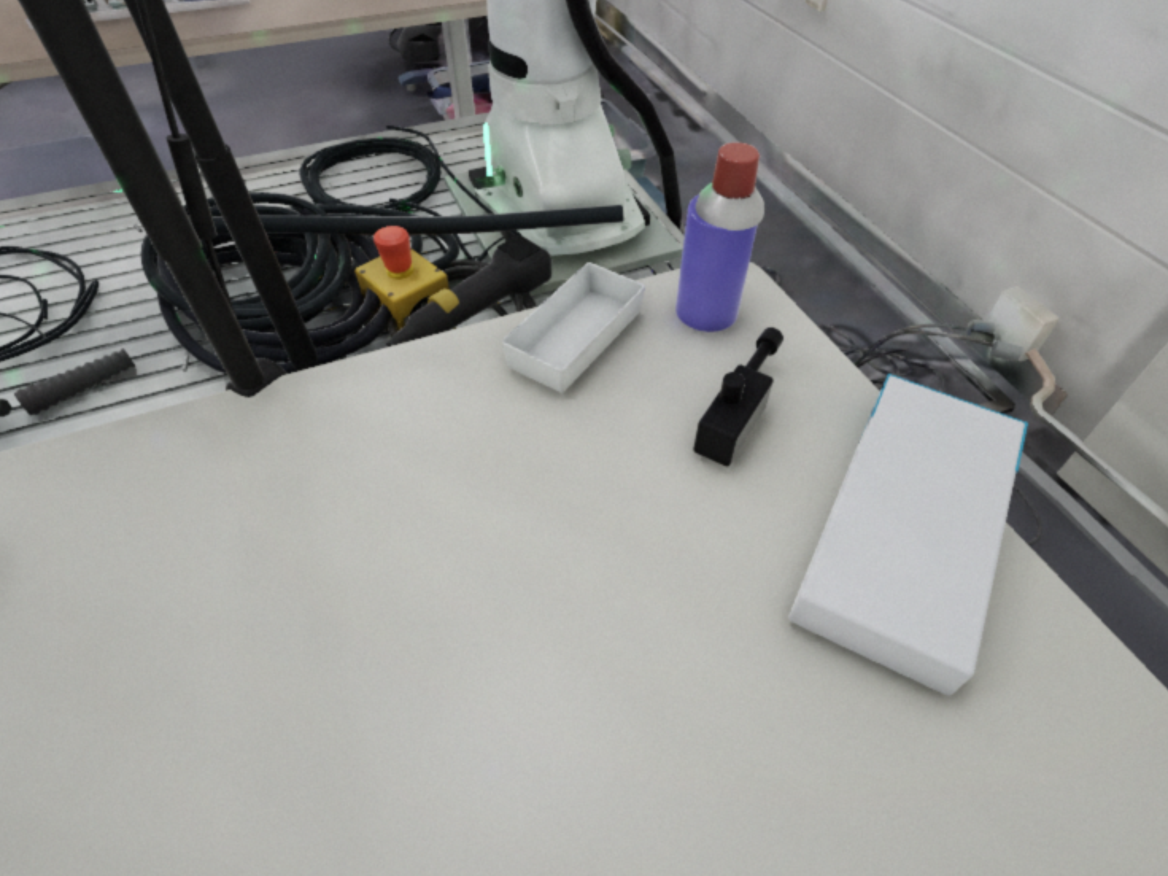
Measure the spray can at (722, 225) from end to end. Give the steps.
Physical size ≈ 15.2 cm
Edges: (696, 328), (743, 143)
Size in pixels = √((743 - 696)² + (328 - 143)²) = 191 px
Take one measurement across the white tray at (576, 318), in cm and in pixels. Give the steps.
Physical size ≈ 6.4 cm
Edges: (548, 298), (603, 351)
Size in pixels = √((603 - 548)² + (351 - 298)²) = 76 px
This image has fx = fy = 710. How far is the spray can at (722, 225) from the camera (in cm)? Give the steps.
Distance from the camera = focal length × physical size / size in pixels = 710 × 15.2 / 191 = 56.5 cm
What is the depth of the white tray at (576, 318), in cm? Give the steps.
Distance from the camera = focal length × physical size / size in pixels = 710 × 6.4 / 76 = 59.8 cm
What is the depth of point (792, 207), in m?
2.258
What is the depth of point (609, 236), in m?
0.788
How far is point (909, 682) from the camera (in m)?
0.417
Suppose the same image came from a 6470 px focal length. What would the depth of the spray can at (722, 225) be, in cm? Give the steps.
Distance from the camera = focal length × physical size / size in pixels = 6470 × 15.2 / 191 = 514.9 cm
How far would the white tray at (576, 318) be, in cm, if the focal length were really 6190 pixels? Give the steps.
Distance from the camera = focal length × physical size / size in pixels = 6190 × 6.4 / 76 = 521.3 cm
